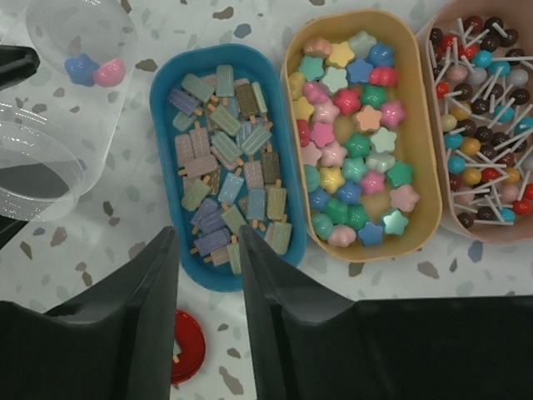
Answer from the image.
Would the gripper have to move left or right to meet point (7, 65)?
left
Which way is the ice lolly seen at (221, 255) from the fingertips, left or right, and how far, in cm? Just the number. Positive means right.
+1.1
Gripper needs to go left or right to reach the star candy seen at (361, 215)?
right
Which way to point (150, 212) from the tool tip, left or right?
left
Should you shift left or right to be lined up with the round lollipop seen at (471, 127)?
right
